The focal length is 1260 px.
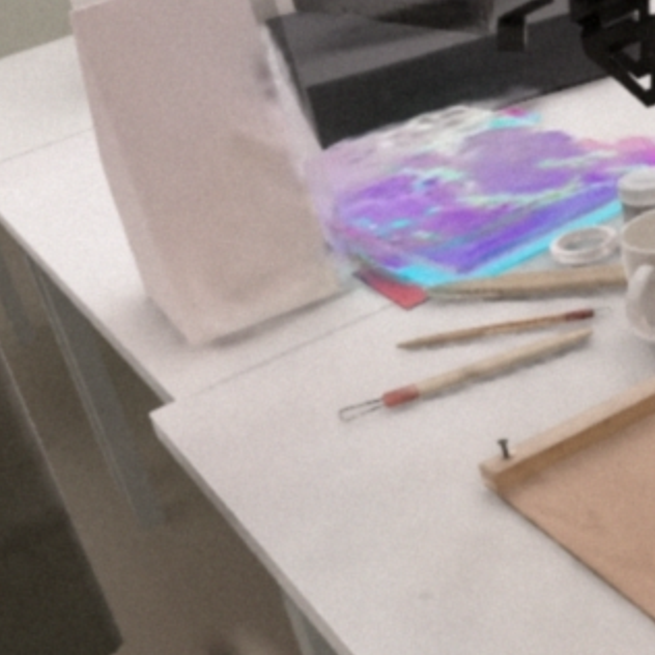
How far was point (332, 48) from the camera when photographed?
5.940 ft

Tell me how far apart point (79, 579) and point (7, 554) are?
0.055 metres

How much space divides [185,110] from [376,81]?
0.533 meters

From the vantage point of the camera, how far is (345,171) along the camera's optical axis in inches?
58.86

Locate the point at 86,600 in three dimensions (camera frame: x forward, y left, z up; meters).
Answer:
(0.888, 0.166, -0.188)

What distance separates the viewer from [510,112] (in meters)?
1.625

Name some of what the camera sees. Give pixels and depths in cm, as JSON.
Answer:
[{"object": "pale pinkish bag", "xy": [195, 108], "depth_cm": 115.9}]

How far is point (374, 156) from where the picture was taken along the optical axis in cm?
151.5

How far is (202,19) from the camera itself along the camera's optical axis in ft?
3.756

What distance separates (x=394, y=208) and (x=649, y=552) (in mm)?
673

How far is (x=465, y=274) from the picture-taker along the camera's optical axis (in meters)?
1.190

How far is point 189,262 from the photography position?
1196mm

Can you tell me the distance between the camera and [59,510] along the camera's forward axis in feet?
2.799

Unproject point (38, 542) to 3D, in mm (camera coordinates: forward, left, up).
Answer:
(862, 193, -143)
